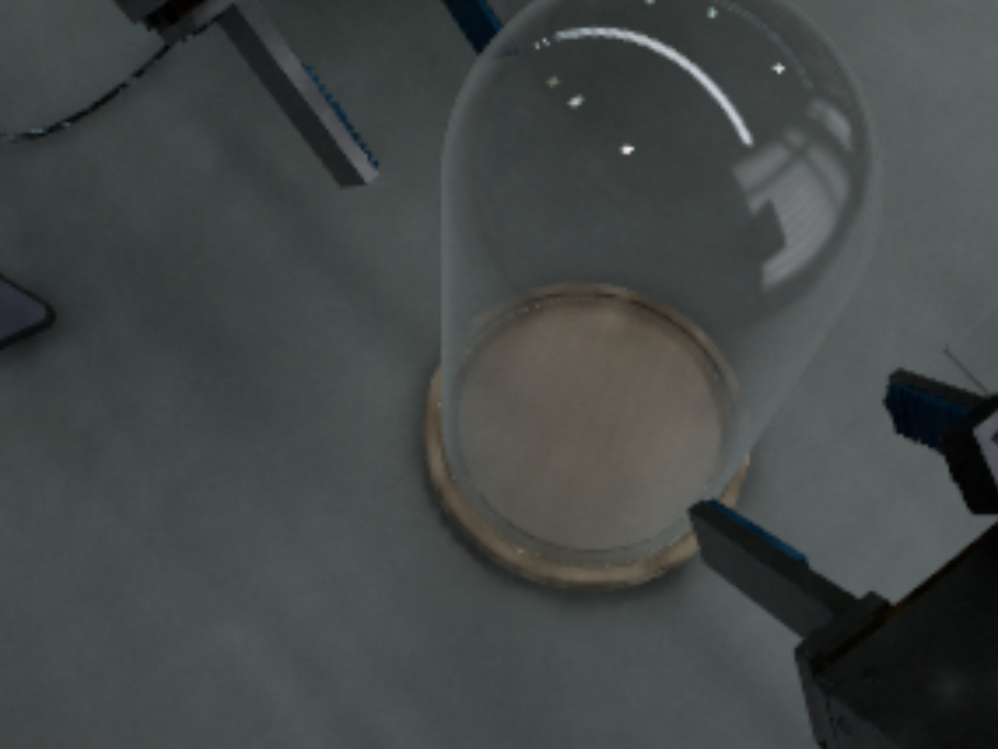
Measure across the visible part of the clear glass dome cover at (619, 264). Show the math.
Physical span ≈ 13.4 cm
Edges: (441, 264), (867, 264)
Apparent span = 867 - 441 = 426 px
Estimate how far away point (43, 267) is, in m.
0.568
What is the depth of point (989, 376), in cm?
54.3
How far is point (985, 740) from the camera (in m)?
0.174
